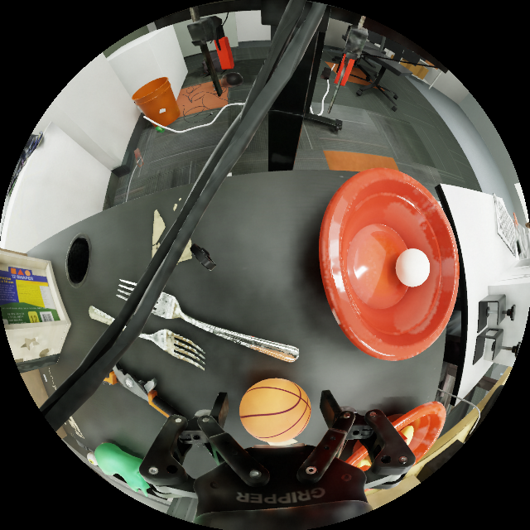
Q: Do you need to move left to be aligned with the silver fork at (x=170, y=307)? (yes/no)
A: yes
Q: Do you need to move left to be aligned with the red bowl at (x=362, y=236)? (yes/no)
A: no
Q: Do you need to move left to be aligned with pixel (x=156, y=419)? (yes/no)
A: yes
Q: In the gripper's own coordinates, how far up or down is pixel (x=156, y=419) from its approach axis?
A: down by 77 mm
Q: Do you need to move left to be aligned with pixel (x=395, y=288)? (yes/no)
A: no
